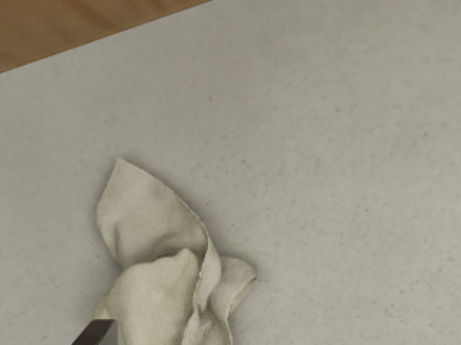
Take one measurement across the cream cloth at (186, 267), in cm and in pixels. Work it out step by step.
Physical size ≈ 13.5 cm
Opposite edges: (120, 265), (255, 270)
Apparent size = √((255 − 120)² + (270 − 265)²) = 135 px
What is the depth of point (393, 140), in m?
0.704
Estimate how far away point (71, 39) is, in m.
0.224
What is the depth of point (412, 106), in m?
0.710
